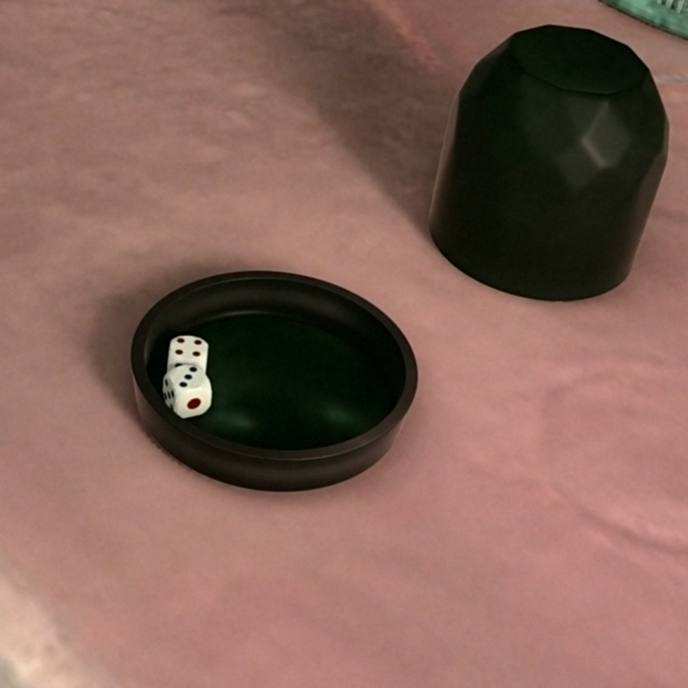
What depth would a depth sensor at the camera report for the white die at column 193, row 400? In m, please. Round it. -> 0.41 m
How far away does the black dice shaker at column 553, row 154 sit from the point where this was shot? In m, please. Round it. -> 0.45 m
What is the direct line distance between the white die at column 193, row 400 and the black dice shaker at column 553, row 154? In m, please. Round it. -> 0.14 m
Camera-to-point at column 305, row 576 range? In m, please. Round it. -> 0.38 m
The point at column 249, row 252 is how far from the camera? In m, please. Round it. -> 0.48 m
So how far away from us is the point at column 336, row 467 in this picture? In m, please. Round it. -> 0.39 m
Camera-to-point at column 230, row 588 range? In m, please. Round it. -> 0.37 m
